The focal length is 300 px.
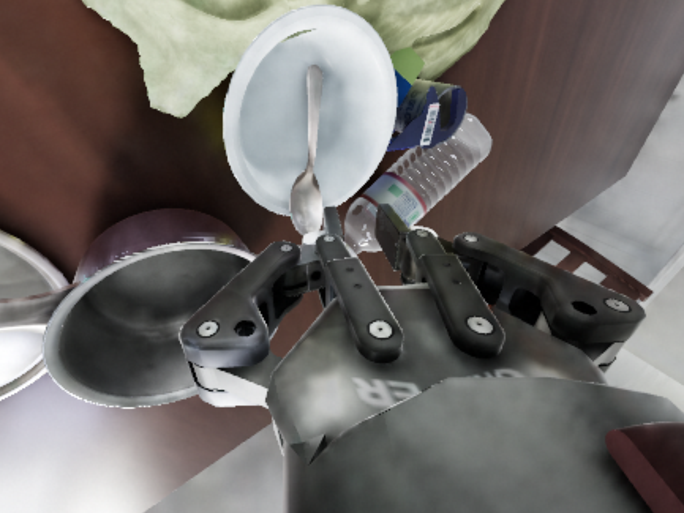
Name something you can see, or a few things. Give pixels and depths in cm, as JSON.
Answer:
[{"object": "metal pot", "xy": [120, 344], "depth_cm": 23.3}]

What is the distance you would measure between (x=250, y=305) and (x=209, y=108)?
0.18 meters

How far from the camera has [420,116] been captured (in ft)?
0.82

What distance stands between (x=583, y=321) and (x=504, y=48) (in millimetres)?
371

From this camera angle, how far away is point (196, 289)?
27.9cm

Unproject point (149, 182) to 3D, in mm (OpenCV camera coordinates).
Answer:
(-150, -58, 205)

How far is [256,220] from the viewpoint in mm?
278

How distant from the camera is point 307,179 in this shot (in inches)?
8.93

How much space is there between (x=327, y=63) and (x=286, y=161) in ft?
0.28

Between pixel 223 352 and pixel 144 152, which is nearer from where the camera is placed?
pixel 223 352

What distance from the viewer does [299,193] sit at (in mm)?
226

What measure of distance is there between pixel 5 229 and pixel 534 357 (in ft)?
0.95

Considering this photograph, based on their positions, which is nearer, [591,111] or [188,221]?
[188,221]

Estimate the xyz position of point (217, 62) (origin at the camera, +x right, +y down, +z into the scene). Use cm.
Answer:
(-7.0, -10.6, 14.7)

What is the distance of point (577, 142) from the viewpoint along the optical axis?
57.8 cm

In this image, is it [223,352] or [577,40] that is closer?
[223,352]

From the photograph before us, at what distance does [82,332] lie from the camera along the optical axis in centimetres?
20.0

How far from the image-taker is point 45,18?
0.435 feet
